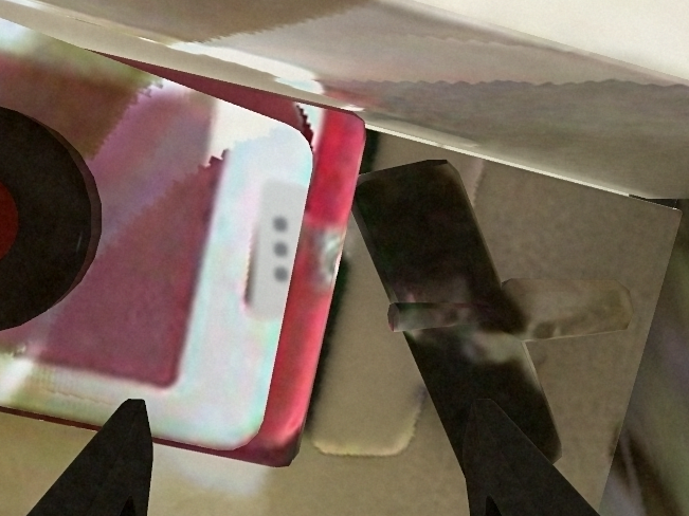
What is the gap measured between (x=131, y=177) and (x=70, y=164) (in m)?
0.017

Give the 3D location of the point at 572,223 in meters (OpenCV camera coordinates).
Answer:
(0.061, -0.009, 0.197)

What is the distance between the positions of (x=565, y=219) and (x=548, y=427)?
2.18 inches

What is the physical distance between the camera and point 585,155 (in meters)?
0.169

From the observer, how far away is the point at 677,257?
0.200 metres

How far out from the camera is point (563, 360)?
20.0 centimetres

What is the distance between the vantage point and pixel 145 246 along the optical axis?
0.148 metres

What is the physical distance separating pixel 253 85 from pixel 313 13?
3.18 inches

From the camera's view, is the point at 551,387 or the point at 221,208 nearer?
the point at 221,208

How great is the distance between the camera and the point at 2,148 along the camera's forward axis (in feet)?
0.413

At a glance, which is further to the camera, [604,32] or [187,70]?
[187,70]

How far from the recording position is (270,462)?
170 millimetres

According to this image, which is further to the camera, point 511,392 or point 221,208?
point 511,392

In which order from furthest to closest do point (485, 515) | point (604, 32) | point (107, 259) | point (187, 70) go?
point (187, 70) > point (107, 259) > point (485, 515) > point (604, 32)

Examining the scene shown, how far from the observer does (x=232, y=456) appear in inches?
6.65

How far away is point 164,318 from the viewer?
0.491 ft

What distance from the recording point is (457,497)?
0.198m

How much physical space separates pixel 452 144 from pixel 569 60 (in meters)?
0.105

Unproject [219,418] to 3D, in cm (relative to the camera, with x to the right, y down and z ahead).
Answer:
(-2.7, 3.5, 15.4)

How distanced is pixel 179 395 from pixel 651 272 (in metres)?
0.133

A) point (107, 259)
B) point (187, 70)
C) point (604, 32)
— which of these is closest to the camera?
point (604, 32)

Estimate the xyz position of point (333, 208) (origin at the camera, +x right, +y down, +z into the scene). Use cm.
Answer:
(-0.3, -1.2, 16.7)

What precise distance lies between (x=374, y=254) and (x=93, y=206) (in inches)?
2.79
